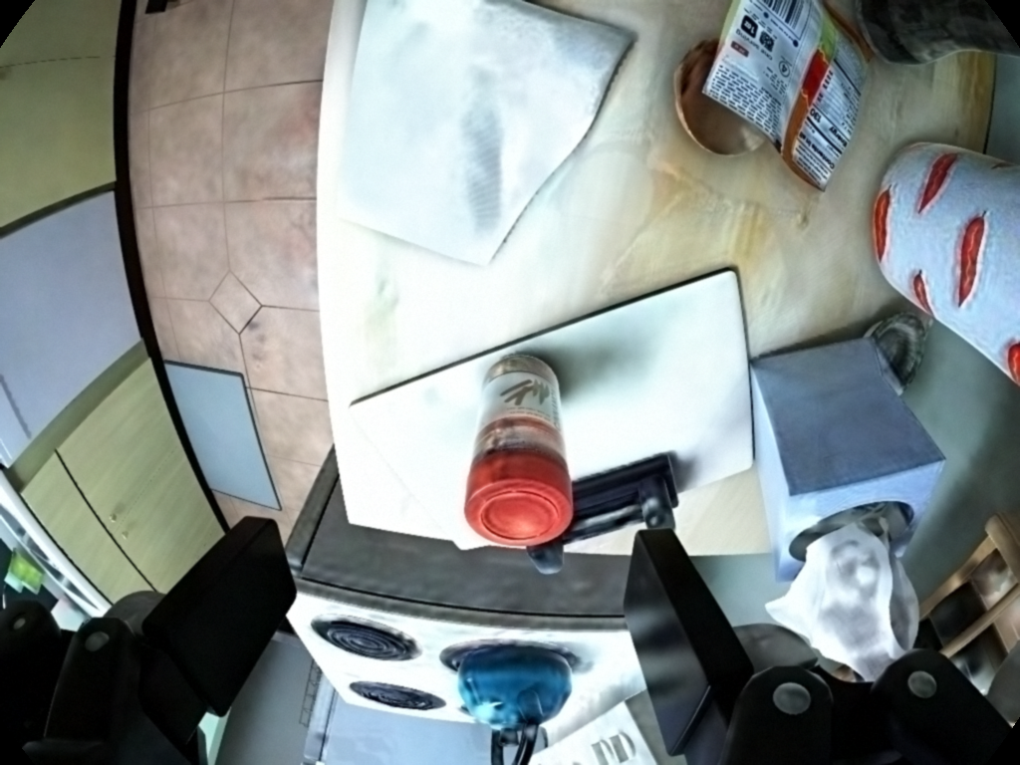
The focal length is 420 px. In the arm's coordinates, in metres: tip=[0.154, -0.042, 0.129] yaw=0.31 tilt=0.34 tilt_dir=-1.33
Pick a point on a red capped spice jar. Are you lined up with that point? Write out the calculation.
Red capped spice jar: at (509, 423)
Going straight down, the gripper lands at: (498, 260)
Gap right in the picture ~ 0.009 m
Gap up in the picture ~ -0.063 m
Picture right, in the arm's axes = (cos(yaw), sin(yaw)) = (cos(0.31), sin(0.31)) = (0.952, 0.305)
Picture up, in the arm's axes = (-sin(yaw), cos(yaw)) = (-0.305, 0.952)
Move = gap right * picture right + gap up * picture up = 0.009 * (0.952, 0.305) + (-0.063) * (-0.305, 0.952) = (0.028, -0.057) m
Goal = tip + move = (0.154, -0.042) + (0.028, -0.057) = (0.182, -0.099) m
Length of the move = sqrt(0.028**2 + (-0.057)**2) = 0.064 m
Lined up (within 0.02 m)? 0.064 >= 0.02, so no
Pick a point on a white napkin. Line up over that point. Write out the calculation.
White napkin: at (413, 157)
Going straight down, the gripper lands at: (498, 260)
Gap right in the picture ~ -0.048 m
Gap up in the picture ~ 0.067 m
Picture right, in the arm's axes = (cos(yaw), sin(yaw)) = (cos(0.31), sin(0.31)) = (0.952, 0.305)
Picture up, in the arm's axes = (-sin(yaw), cos(yaw)) = (-0.305, 0.952)
Move = gap right * picture right + gap up * picture up = -0.048 * (0.952, 0.305) + 0.067 * (-0.305, 0.952) = (-0.066, 0.049) m
Goal = tip + move = (0.154, -0.042) + (-0.066, 0.049) = (0.088, 0.007) m
Length of the move = sqrt((-0.066)**2 + 0.049**2) = 0.082 m
Lined up already (within 0.02 m)? 0.082 >= 0.02, so no
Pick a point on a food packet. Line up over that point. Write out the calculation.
Food packet: at (756, 62)
Going straight down, the gripper lands at: (498, 260)
Gap right in the picture ~ 0.133 m
Gap up in the picture ~ 0.133 m
Picture right, in the arm's axes = (cos(yaw), sin(yaw)) = (cos(0.31), sin(0.31)) = (0.952, 0.305)
Picture up, in the arm's axes = (-sin(yaw), cos(yaw)) = (-0.305, 0.952)
Move = gap right * picture right + gap up * picture up = 0.133 * (0.952, 0.305) + 0.133 * (-0.305, 0.952) = (0.086, 0.167) m
Goal = tip + move = (0.154, -0.042) + (0.086, 0.167) = (0.240, 0.125) m
Length of the move = sqrt(0.086**2 + 0.167**2) = 0.188 m
Lined up already (within 0.02 m)? 0.188 >= 0.02, so no
